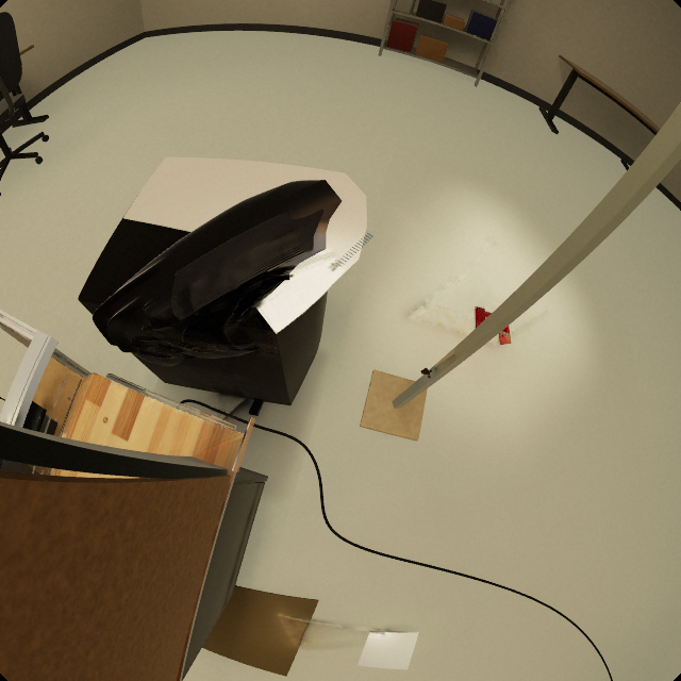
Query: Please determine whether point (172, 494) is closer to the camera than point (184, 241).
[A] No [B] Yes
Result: [B]
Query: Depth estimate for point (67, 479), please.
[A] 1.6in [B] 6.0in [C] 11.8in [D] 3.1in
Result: [D]
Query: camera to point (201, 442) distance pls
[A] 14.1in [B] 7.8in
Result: [A]
